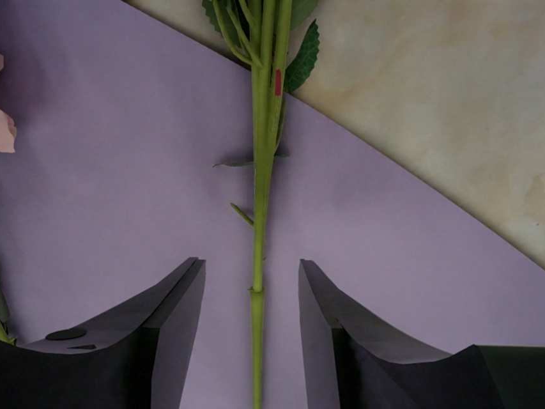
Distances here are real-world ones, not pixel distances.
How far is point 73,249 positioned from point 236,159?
3.96 inches

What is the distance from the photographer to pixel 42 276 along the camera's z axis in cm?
20.0

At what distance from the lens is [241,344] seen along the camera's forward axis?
0.700 feet

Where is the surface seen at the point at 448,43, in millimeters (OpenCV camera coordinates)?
(65, -59, 134)

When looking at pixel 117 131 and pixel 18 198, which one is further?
pixel 18 198

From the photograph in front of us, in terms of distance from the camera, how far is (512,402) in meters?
0.03

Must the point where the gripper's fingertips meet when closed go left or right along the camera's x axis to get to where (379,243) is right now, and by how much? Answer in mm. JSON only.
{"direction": "right", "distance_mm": 58}

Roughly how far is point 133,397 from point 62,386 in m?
0.03

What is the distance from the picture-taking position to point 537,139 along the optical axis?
147 millimetres

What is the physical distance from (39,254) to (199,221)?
0.290 feet

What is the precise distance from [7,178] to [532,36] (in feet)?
0.74

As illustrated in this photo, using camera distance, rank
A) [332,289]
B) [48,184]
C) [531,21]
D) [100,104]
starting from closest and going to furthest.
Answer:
[332,289]
[531,21]
[100,104]
[48,184]

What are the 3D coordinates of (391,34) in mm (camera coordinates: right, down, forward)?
(44, -62, 134)

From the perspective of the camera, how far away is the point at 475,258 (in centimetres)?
17.3

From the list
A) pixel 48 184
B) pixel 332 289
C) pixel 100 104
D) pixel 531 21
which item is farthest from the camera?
pixel 48 184

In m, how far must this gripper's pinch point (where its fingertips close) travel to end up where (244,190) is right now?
0.03

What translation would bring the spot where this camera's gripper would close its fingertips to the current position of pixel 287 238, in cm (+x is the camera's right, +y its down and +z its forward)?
(1.4, -0.1, 3.4)

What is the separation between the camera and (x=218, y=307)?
0.663 feet

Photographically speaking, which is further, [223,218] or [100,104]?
[223,218]

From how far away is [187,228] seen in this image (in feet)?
0.59

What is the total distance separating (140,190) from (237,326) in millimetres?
93

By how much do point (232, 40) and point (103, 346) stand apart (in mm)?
110

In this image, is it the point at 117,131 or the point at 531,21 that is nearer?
the point at 531,21

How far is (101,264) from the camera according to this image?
193 mm

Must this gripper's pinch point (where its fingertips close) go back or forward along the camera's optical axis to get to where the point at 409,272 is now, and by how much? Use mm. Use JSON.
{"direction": "forward", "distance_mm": 40}

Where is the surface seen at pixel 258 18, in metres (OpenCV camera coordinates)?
(-0.005, -0.062, 0.123)

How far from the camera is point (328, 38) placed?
13.6 centimetres
